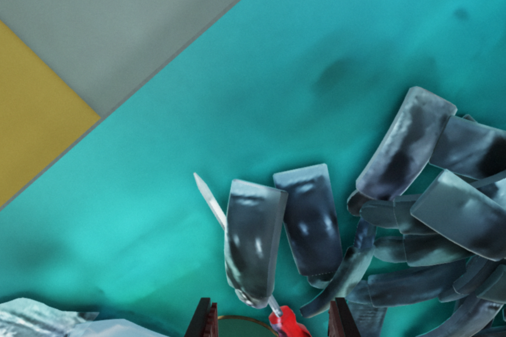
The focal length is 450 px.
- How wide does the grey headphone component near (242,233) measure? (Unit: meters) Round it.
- 0.03 m
